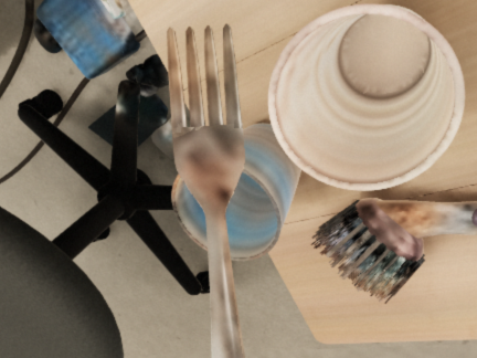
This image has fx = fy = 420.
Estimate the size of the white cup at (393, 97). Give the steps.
Actual span ≈ 8.7 cm
Endpoints: (268, 97), (464, 97)
Span in pixels = 464 - 268 = 196 px
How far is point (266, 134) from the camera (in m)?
0.314
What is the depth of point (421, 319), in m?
0.387
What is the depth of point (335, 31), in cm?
24.5
